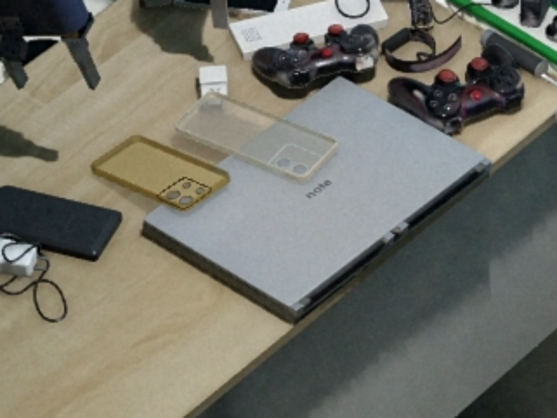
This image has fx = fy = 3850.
[INFO] the silver laptop seen at (268, 212) z-depth: 4.41 m
[INFO] line length the black watch band seen at (431, 65) to the silver laptop seen at (268, 212): 0.33 m
[INFO] camera-to-black game controller seen at (360, 52) distance: 4.57 m
[INFO] the spot at (217, 209) z-depth: 4.42 m
[INFO] depth reading for the black watch band seen at (431, 65): 4.61 m
[INFO] the amber phone case seen at (146, 160) depth from viewpoint: 4.51 m
[INFO] measured depth of the spot at (26, 368): 4.27 m
